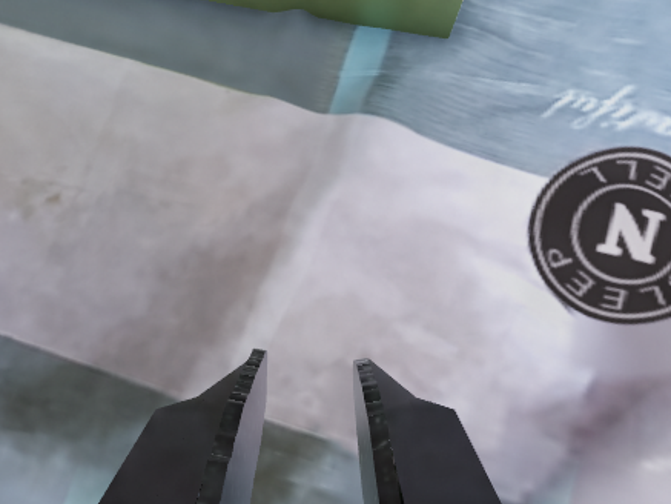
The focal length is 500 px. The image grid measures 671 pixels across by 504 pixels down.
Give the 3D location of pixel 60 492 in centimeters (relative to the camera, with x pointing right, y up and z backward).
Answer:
(-10.1, -8.8, -17.8)

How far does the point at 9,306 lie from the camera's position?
0.194 m

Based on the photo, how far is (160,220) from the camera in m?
0.204

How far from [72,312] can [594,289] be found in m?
0.210

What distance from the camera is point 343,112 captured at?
21.6cm

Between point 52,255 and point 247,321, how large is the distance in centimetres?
8.8

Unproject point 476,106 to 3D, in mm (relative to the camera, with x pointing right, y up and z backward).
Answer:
(62, 64, -223)

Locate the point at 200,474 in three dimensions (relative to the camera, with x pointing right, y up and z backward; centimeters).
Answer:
(-1.7, -2.7, -6.0)

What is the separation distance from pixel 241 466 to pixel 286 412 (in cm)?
12.0

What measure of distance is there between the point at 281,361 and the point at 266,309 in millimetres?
21

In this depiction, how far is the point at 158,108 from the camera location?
0.217 metres

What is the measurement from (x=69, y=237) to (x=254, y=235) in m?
0.078

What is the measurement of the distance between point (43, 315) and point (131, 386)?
0.156 feet

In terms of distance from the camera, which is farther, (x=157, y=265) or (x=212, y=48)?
(x=212, y=48)

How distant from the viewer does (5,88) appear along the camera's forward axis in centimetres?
22.0

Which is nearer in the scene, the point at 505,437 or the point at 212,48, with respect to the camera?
the point at 505,437

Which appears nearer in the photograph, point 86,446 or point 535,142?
point 86,446

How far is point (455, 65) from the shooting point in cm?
22.5

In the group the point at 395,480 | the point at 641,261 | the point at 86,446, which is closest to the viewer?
the point at 395,480

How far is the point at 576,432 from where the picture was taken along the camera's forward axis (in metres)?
0.185

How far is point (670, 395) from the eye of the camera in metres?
0.195

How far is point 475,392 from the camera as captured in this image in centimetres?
18.9

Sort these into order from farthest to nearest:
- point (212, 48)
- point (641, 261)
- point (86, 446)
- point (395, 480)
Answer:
1. point (212, 48)
2. point (641, 261)
3. point (86, 446)
4. point (395, 480)
